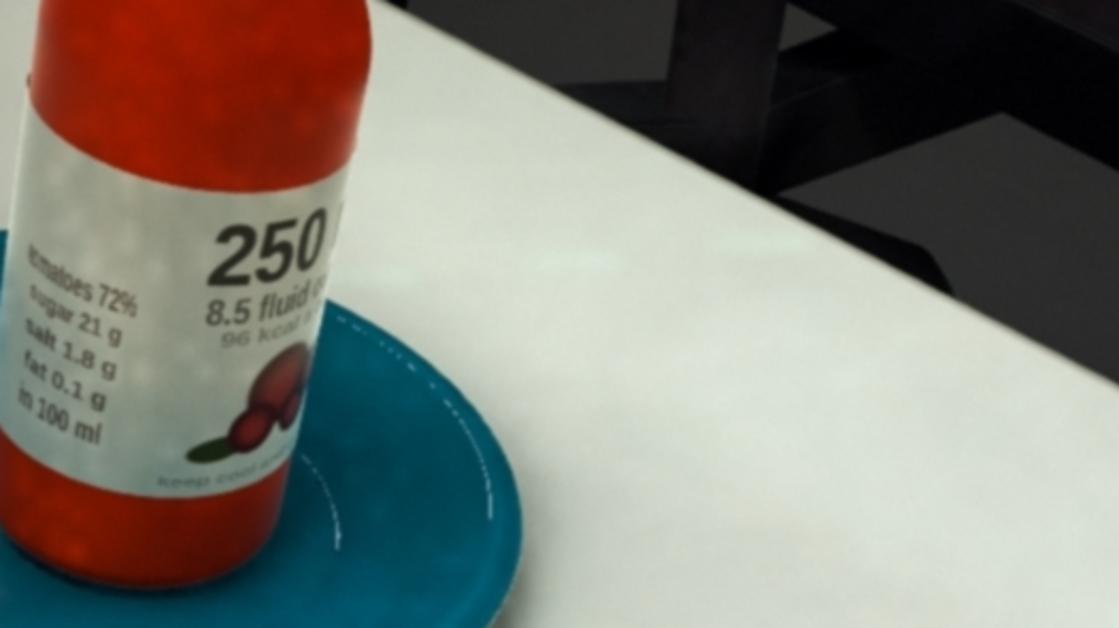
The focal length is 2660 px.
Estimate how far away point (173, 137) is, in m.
0.261
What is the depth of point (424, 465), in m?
0.322
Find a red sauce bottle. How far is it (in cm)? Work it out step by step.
Pixel: (152, 11)
Edges: (10, 205), (333, 255)
Size in the image = √((333 - 10)² + (255 - 205)²) = 327 px
Actual size ≈ 3.3 cm
Depth = focal length · actual size / size in the image = 2660 · 3.3 / 327 = 26.8 cm
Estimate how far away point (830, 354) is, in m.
0.368
